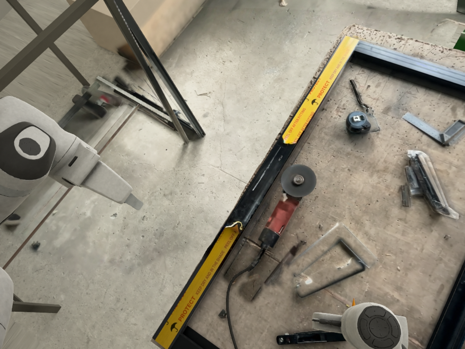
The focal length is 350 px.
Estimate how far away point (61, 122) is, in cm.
200.5
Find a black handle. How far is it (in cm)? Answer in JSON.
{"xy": [289, 338], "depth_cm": 90.5}
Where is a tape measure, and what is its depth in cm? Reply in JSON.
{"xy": [358, 125], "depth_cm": 108.6}
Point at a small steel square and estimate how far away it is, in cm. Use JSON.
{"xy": [436, 135], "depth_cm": 106.3}
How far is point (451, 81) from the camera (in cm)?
109.8
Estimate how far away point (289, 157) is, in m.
1.097
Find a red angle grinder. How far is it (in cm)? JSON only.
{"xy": [301, 180], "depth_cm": 100.2}
